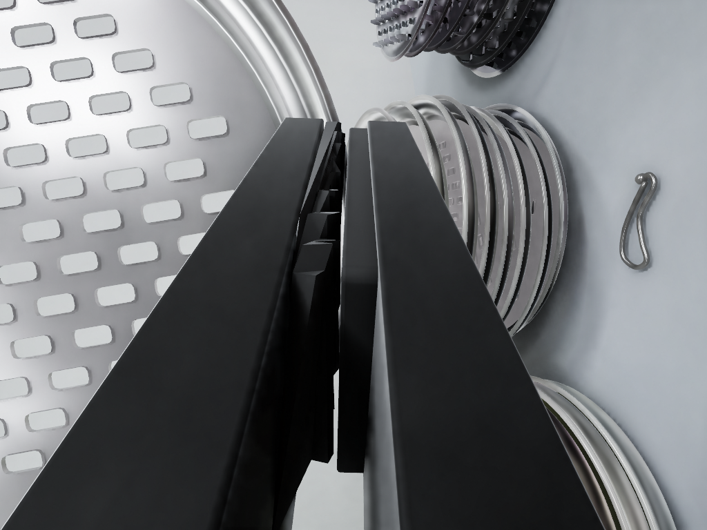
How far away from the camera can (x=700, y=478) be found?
0.554ft

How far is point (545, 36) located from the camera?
25.4 centimetres

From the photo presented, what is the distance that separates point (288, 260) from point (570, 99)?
24.7cm

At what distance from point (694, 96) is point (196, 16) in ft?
0.597

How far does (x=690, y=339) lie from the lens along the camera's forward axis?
0.173m

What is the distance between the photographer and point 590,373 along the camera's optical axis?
22.0 cm

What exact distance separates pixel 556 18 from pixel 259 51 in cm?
22.4

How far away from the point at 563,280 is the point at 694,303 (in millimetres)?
70

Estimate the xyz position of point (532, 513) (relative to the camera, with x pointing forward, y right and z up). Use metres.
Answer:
(0.019, 0.007, -0.010)

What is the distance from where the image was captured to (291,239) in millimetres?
39

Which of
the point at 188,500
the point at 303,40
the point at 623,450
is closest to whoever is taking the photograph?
the point at 188,500

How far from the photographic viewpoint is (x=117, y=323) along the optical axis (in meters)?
0.093

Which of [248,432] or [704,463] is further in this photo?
[704,463]

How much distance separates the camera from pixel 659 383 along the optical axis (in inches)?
7.28

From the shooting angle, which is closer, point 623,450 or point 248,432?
point 248,432

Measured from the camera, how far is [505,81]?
11.41 inches

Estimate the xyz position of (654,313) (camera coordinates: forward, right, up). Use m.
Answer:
(0.187, 0.126, -0.020)

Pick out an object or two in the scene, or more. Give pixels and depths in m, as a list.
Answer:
- toothed disc [404,46]: 0.279 m
